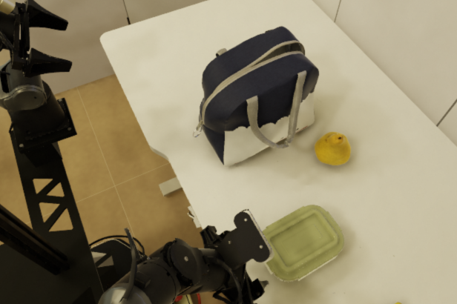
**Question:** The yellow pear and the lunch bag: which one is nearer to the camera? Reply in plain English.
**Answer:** The closer one is the lunch bag.

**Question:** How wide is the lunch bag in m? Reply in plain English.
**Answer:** About 0.243 metres, judging by the image.

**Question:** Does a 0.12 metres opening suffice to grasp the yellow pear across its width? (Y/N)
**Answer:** Y

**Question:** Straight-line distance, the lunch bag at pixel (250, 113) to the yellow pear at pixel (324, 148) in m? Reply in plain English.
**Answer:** Straight line: 0.200 metres.

